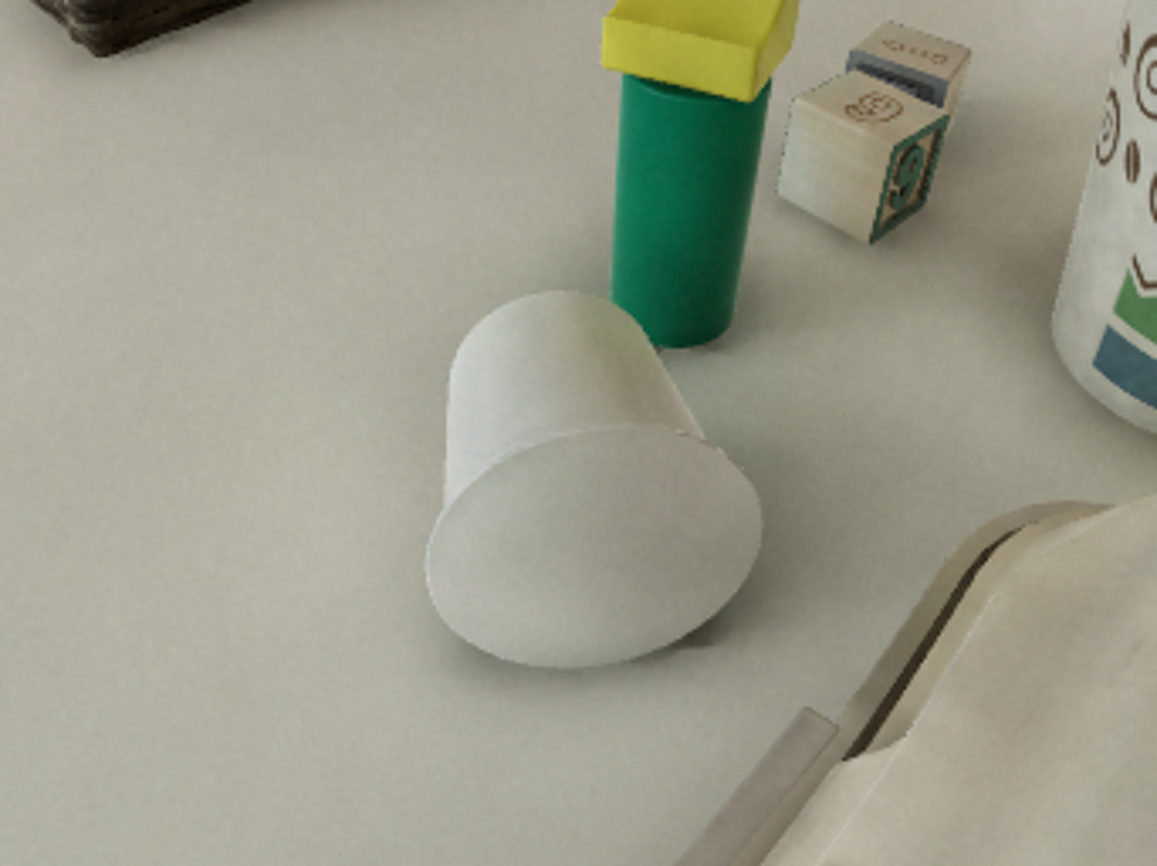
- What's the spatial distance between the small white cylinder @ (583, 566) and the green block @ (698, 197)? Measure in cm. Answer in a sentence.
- The 3D distance between the small white cylinder @ (583, 566) and the green block @ (698, 197) comes to 7.6cm.
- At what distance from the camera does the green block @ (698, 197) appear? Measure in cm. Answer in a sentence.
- The green block @ (698, 197) lies at roughly 17.7cm from the camera.
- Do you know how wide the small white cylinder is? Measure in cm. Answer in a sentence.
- A grasp on the small white cylinder requires a jaw opening of about 4.5cm.
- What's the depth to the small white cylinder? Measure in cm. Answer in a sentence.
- Measured from the camera, the small white cylinder is 13.5cm away.
